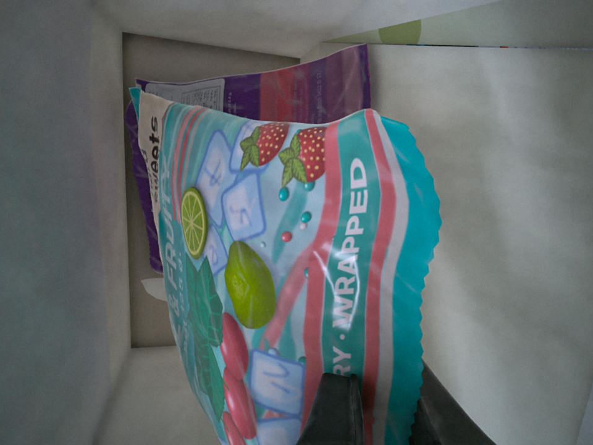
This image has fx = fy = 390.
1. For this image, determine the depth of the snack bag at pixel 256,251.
87 mm.
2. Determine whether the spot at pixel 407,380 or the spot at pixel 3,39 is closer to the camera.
The spot at pixel 407,380.
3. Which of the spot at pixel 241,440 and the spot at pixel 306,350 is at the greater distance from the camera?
The spot at pixel 241,440.
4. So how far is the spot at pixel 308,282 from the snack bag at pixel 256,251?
15 mm.
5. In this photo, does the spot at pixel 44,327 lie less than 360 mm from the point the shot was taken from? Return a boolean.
True
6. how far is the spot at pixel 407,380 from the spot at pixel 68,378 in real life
154 mm.
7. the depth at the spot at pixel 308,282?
79 mm.
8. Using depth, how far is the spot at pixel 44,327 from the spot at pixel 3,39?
93 mm.
